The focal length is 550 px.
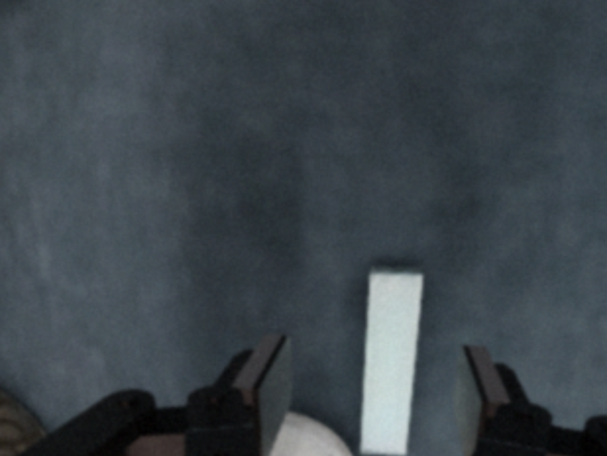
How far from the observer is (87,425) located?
9.7 centimetres

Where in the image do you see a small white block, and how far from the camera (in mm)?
(384, 354), 193 mm

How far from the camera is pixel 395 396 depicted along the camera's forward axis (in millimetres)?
197

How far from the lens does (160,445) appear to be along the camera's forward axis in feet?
0.343

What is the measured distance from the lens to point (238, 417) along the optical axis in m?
0.103

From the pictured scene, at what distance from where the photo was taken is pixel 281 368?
0.142 m

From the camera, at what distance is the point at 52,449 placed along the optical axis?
0.088 metres

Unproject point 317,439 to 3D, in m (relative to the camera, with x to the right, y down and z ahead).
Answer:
(0.004, 0.080, 0.198)

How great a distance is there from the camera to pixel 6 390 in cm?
24.1

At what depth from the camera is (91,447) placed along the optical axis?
9.0 cm

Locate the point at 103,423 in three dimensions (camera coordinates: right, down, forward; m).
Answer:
(-0.041, 0.037, 0.099)
